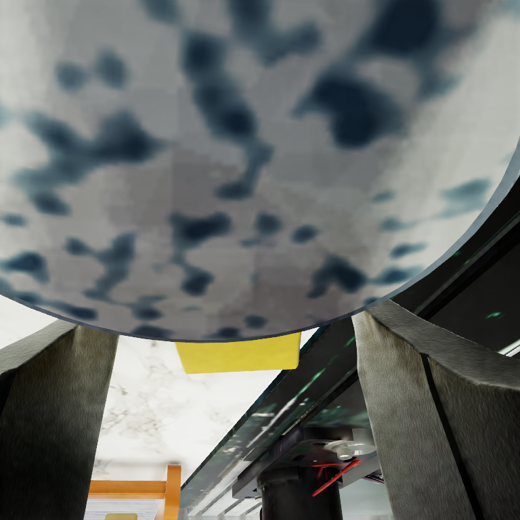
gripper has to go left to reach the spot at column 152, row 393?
Yep.
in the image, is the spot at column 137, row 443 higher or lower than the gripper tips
Lower.
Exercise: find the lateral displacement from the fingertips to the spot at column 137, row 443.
7.8 cm left.
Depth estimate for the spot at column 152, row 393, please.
~24.0 cm.
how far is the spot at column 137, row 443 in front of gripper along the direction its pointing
~0.7 cm.
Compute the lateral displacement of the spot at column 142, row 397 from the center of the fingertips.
5.7 cm left.
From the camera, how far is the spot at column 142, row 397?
~24.4 cm.
